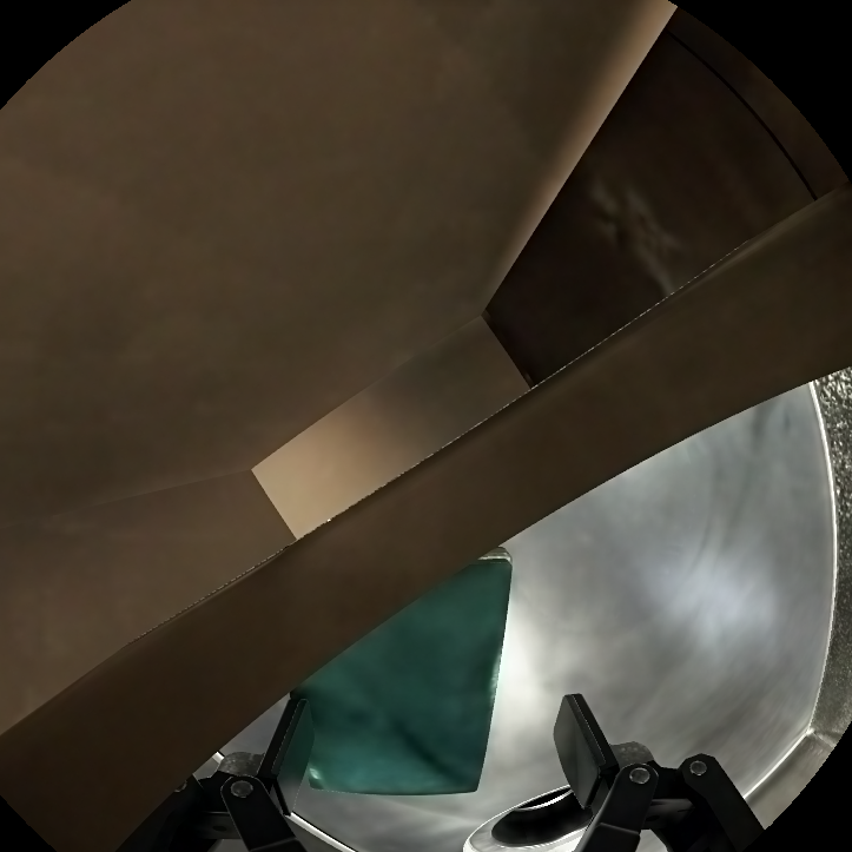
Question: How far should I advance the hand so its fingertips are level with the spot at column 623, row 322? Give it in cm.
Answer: 23.4 cm.

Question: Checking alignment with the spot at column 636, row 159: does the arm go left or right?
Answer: Right.

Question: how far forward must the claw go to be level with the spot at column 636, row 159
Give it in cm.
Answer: 7.9 cm.

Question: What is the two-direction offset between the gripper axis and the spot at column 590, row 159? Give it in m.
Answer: Right by 0.162 m; up by 0.352 m.

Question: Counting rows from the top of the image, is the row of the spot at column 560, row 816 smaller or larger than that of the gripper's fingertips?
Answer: Larger.

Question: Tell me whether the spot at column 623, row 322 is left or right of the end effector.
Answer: Right.

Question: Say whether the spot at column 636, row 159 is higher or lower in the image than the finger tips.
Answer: Higher.

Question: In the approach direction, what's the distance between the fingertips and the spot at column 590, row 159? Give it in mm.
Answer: 122 mm.

